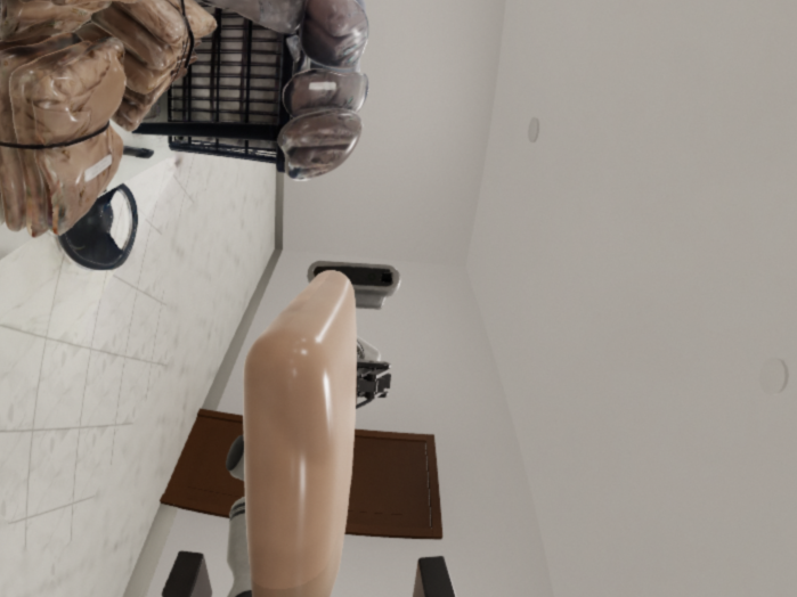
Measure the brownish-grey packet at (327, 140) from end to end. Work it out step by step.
Real span ≈ 12.9 cm
Edges: (284, 152), (361, 132)
Span in pixels = √((361 - 284)² + (152 - 132)²) = 80 px
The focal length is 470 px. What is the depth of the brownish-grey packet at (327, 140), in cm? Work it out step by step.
Depth = focal length × real span / span in pixels = 470 × 12.9 / 80 = 75.8 cm
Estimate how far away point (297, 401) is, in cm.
13.7
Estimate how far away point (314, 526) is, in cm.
14.4
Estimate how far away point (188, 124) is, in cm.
74.1
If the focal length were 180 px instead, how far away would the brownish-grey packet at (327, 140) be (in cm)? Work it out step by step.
Depth = focal length × real span / span in pixels = 180 × 12.9 / 80 = 29.0 cm
